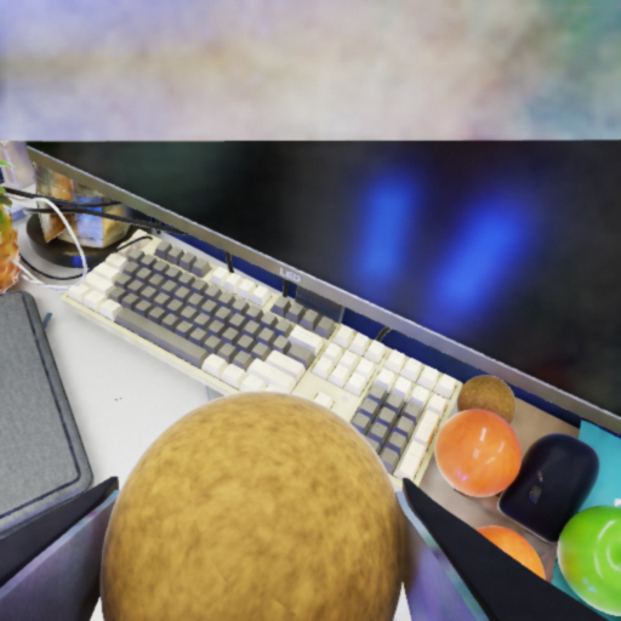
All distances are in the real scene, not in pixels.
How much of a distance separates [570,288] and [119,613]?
0.328 m

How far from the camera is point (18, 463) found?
1.452 feet

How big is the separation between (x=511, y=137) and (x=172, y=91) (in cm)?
1.5

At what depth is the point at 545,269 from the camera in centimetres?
33.5

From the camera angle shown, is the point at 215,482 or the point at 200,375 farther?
the point at 200,375

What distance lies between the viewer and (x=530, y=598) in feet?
0.227

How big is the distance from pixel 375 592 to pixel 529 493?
1.373 ft

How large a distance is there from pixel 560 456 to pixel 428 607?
0.434 metres

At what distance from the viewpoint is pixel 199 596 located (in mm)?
80

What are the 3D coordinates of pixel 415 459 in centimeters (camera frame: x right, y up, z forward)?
(9.7, -13.7, 46.9)

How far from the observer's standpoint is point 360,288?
0.419 meters

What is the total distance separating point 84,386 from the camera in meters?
0.536

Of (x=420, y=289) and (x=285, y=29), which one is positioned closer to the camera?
(x=285, y=29)

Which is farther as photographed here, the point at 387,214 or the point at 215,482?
the point at 387,214

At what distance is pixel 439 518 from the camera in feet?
0.308

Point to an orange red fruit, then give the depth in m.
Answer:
[466, 455], 0.438 m

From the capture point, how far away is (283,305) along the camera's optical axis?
57.4cm

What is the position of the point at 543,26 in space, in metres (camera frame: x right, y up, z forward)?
(0.008, 0.010, 0.017)
